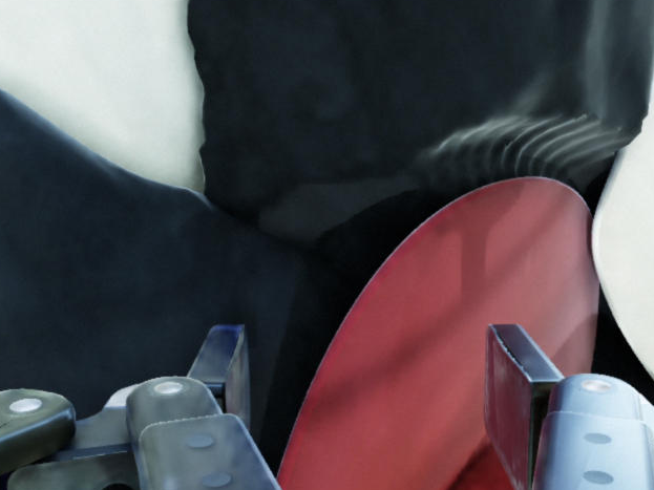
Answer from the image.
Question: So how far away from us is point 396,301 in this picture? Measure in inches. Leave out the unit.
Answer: 6

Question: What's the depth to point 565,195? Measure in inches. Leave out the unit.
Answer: 9

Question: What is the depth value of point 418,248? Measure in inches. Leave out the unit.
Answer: 7

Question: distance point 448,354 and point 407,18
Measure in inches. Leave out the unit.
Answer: 3

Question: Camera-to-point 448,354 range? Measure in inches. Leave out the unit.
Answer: 7

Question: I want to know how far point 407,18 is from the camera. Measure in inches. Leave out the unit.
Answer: 7

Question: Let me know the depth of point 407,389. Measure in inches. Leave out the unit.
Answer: 7

